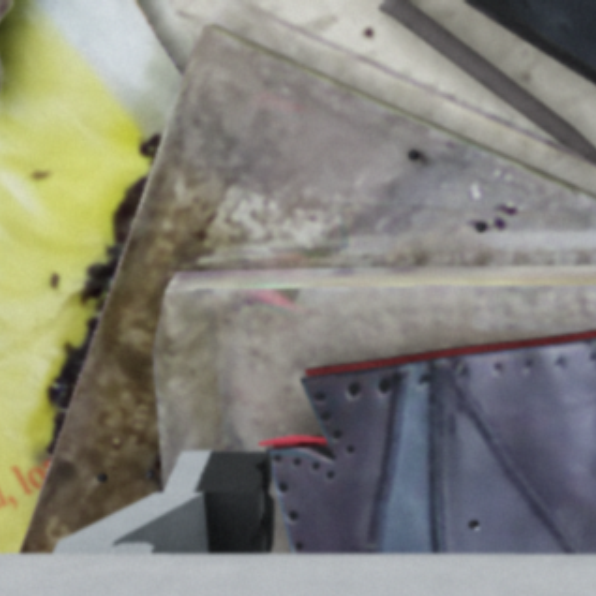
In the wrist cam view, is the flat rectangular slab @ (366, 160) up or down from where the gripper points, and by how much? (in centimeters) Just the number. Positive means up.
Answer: 2.0
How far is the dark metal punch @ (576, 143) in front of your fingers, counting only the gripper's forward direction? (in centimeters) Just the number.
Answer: 18.6
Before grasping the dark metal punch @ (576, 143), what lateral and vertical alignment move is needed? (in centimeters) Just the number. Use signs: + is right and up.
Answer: 4.6, 2.3
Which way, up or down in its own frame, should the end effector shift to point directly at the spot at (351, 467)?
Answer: down
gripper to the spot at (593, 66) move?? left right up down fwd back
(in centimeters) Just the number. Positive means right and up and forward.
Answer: 4.7, 5.0, 16.3
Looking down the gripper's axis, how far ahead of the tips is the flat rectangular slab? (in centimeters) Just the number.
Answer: 17.4
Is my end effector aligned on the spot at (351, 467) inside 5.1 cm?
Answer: no
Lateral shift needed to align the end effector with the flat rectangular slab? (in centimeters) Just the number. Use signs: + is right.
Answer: -2.1
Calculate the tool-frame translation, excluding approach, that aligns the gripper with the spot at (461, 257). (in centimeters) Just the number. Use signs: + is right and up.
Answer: 0.9, -1.2
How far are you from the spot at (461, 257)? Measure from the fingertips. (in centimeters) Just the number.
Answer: 17.6
